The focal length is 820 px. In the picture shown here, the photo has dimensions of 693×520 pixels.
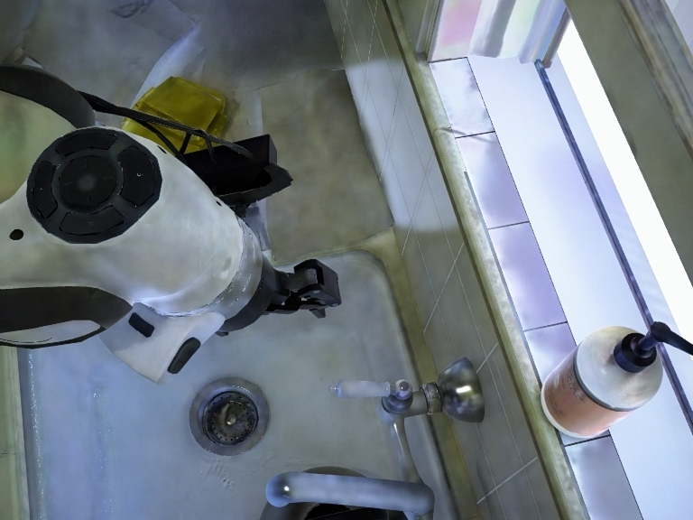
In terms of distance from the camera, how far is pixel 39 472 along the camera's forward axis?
3.148 feet

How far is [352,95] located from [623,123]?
2.117 feet

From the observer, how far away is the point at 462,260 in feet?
2.749

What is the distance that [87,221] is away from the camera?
43.0 cm

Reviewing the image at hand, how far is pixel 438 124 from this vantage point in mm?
859

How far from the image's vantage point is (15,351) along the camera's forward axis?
1.014 metres

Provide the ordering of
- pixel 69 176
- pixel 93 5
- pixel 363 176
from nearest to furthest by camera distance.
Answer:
pixel 69 176 < pixel 363 176 < pixel 93 5

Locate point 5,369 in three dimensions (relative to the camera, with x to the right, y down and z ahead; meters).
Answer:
(-0.411, 0.132, 0.983)

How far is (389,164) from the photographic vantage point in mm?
1066

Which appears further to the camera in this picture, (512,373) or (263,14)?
(263,14)

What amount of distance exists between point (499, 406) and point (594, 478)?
0.129 metres

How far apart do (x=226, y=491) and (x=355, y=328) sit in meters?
0.295

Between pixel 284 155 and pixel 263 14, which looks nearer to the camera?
pixel 284 155

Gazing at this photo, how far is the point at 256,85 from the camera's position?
3.927 feet

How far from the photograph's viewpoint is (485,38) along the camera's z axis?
88.8 centimetres

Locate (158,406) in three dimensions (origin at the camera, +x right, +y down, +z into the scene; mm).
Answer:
(-269, 209, 1164)

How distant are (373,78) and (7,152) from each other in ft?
2.104
